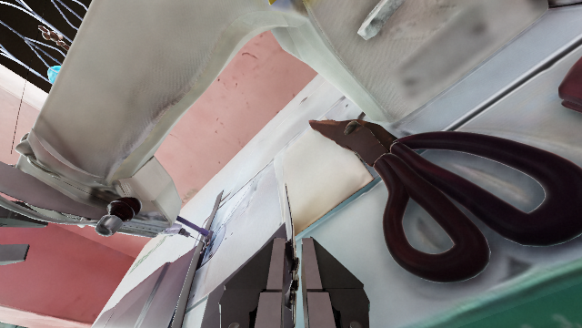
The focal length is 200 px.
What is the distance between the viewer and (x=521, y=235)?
0.244 feet

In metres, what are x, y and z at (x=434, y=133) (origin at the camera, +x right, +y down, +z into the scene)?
(0.089, -0.019, 0.125)

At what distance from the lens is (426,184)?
0.361 ft

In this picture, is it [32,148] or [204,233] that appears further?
[204,233]

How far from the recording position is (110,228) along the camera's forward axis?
189 millimetres

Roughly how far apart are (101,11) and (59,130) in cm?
10.9

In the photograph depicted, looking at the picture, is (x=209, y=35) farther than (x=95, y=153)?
No

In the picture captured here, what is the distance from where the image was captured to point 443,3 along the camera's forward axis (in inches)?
5.09

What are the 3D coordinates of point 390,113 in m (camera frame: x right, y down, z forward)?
(0.081, -0.041, 0.163)

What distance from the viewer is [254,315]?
6.8cm

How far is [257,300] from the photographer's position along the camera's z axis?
7.2 centimetres

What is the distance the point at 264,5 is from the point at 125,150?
0.170 m

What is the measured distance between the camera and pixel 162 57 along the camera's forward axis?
0.149 metres

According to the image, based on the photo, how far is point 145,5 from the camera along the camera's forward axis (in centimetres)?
13.2

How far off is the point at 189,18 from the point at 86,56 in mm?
83

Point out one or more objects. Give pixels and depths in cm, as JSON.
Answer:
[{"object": "sewing machine lever", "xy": [374, 21], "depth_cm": 11.5}, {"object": "flat strip", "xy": [179, 313], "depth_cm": 23.2}, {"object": "machine tension knob", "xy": [110, 222], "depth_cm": 19.1}]

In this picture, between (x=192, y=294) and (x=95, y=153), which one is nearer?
(x=95, y=153)

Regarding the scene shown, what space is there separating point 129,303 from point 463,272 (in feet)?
1.814
